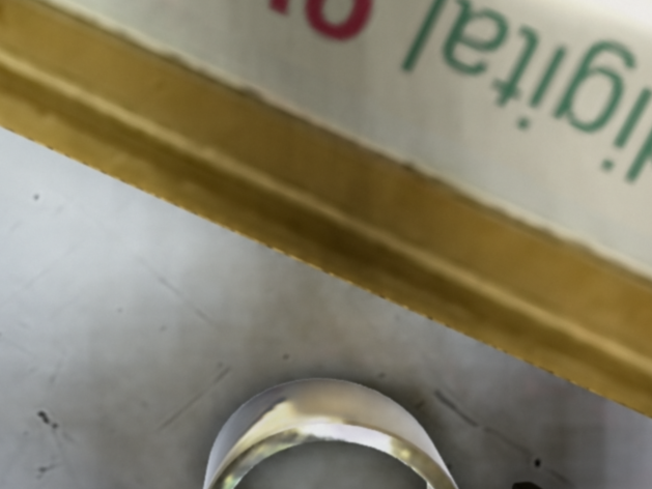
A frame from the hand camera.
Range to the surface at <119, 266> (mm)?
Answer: About 119mm from the camera.
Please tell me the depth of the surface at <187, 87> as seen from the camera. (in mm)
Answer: Maybe 59mm.
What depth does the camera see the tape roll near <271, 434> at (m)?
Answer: The depth is 0.102m.
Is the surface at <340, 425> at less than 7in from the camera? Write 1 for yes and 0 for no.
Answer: 1
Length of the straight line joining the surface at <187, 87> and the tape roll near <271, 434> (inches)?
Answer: Around 2.4in, point to point.
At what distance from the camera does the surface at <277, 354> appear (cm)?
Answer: Looks like 12.1cm.
